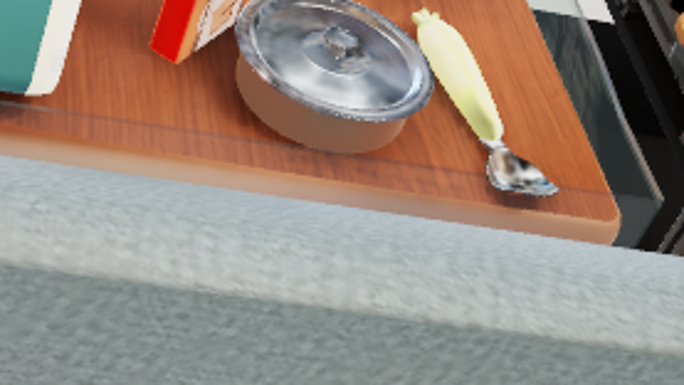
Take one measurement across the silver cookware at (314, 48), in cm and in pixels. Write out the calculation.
Physical size ≈ 10.1 cm
Edges: (237, 17), (431, 95)
Apparent size = sqrt((431 - 237)^2 + (95 - 17)^2) = 209 px
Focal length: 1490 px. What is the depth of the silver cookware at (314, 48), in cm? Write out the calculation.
Distance from the camera = focal length * physical size / apparent size = 1490 * 10.1 / 209 = 72.0 cm
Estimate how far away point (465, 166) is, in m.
0.734
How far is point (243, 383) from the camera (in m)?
0.574
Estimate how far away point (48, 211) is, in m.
0.472
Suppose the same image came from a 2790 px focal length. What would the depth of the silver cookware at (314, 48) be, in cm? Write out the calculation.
Distance from the camera = focal length * physical size / apparent size = 2790 * 10.1 / 209 = 134.8 cm
